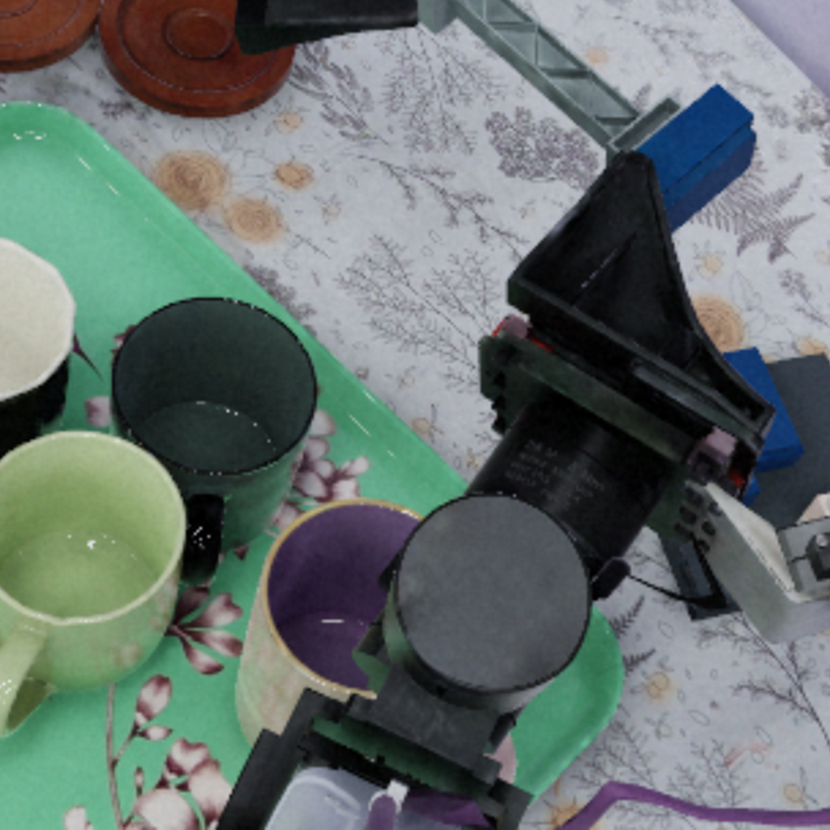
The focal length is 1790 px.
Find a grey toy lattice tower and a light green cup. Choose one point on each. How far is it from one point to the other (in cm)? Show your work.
Grey toy lattice tower: pixel (588, 105), depth ~ 67.8 cm
Light green cup: pixel (47, 580), depth ~ 80.6 cm
Difference across the image ~ 30.5 cm
Depth difference = 80.6 - 67.8 = 12.8 cm
Straight-line distance = sqrt(difference across the image**2 + depth difference**2) = sqrt(30.5**2 + 12.8**2) = 33.1 cm
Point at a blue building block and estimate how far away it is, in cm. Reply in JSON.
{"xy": [689, 156], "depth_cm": 64.9}
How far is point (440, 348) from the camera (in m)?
0.929
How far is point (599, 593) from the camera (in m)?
0.522
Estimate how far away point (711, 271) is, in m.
0.992
